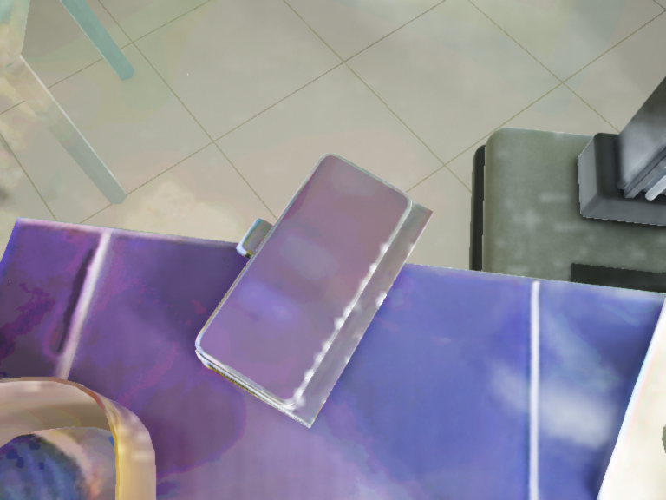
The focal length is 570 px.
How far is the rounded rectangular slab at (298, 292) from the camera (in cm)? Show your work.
Physical size ≈ 16.7 cm
Endpoints: (243, 389), (368, 171)
Size in pixels = √((368 − 243)² + (389 − 171)²) = 251 px
Distance = focal length × physical size / size in pixels = 570 × 16.7 / 251 = 37.9 cm
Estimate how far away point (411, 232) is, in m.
0.396
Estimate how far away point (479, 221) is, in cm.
111.1
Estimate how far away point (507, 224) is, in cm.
101.0
